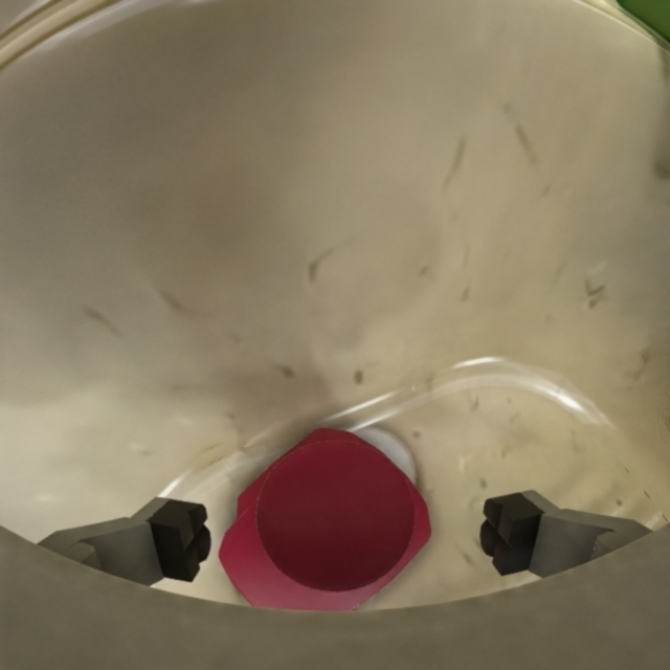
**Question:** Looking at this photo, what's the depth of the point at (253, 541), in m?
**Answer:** About 0.160m.

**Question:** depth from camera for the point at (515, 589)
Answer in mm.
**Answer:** Depth: 32mm.

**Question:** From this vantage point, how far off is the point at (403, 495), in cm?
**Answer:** 9.1cm.

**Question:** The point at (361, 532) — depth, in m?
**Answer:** The point at (361, 532) sits about 0.085m away.

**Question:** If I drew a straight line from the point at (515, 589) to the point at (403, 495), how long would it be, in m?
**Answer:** Close to 0.061m.

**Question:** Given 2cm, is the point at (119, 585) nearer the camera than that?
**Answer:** No

